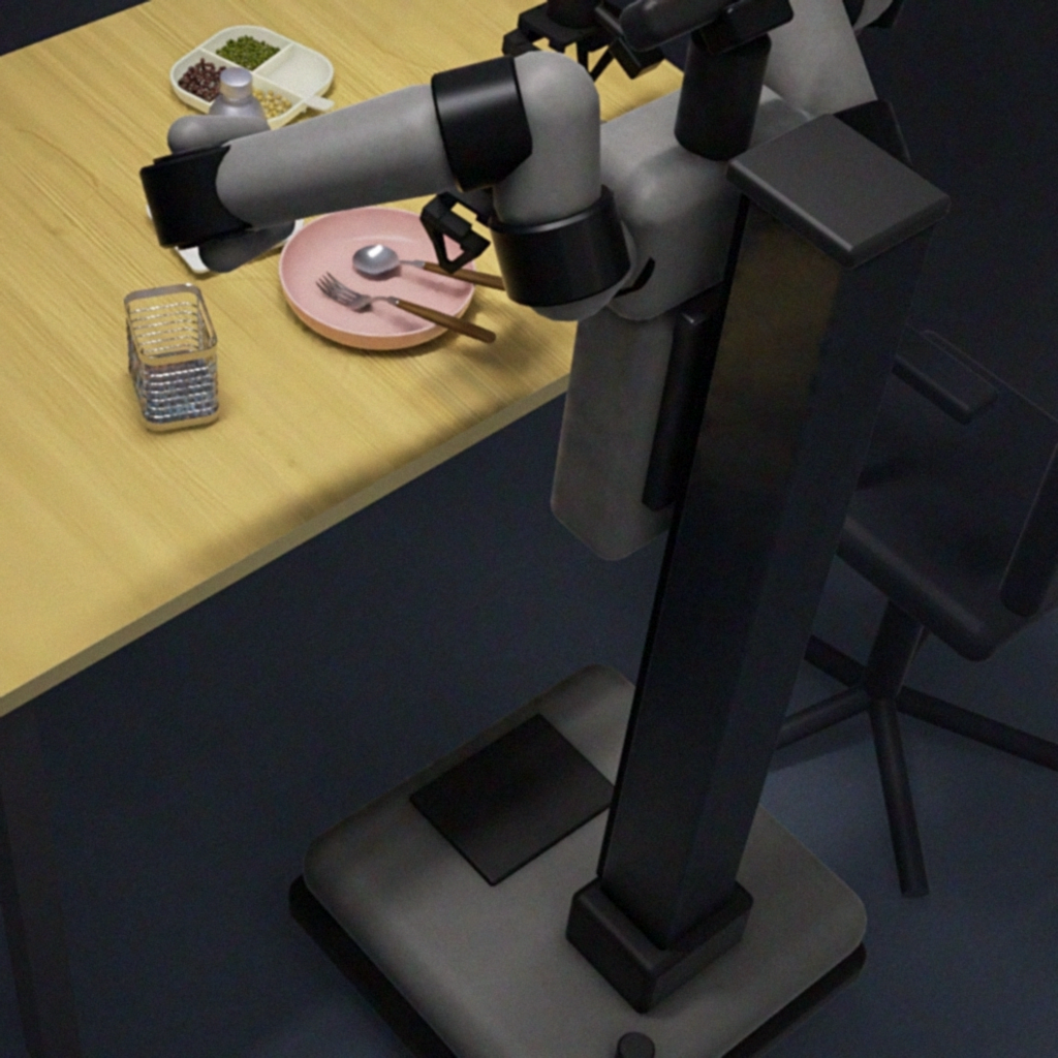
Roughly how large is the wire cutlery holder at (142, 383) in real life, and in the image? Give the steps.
True span ≈ 13.3 cm
Edge pixels: (168, 286), (177, 427)
Apparent span = √((177 − 168)² + (427 − 286)²) = 141 px
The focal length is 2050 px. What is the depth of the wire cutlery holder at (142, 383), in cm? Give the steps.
Depth = focal length × true span / apparent span = 2050 × 13.3 / 141 = 193.4 cm
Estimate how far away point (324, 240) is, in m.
2.134
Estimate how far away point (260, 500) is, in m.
1.892
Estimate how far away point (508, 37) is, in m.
2.084
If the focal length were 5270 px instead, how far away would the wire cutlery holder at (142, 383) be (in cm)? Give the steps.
Depth = focal length × true span / apparent span = 5270 × 13.3 / 141 = 497.1 cm
